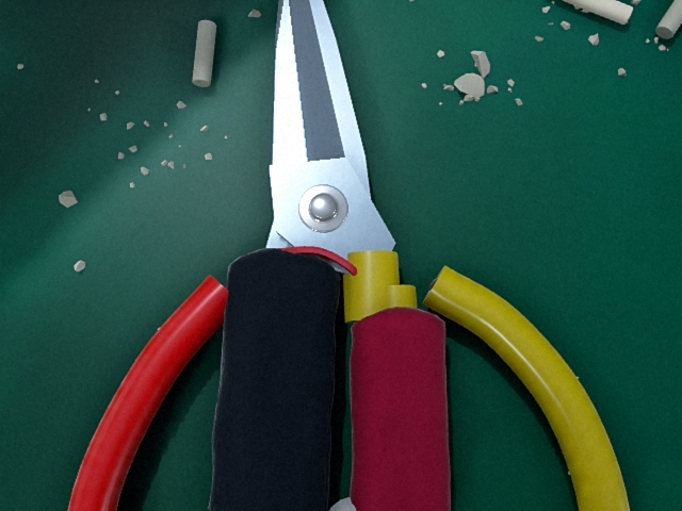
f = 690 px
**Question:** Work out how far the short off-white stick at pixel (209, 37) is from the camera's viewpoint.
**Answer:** ~169 millimetres

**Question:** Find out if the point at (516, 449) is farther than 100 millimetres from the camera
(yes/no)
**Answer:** Yes

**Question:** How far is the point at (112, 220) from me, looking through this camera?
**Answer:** ~165 millimetres

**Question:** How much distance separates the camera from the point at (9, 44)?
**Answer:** ~173 millimetres

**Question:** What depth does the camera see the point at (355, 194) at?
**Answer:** ~154 millimetres

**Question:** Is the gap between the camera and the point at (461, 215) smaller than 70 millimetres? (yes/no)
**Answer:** No

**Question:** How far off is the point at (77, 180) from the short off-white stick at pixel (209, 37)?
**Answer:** ~47 millimetres

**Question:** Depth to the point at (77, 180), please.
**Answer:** ~167 millimetres

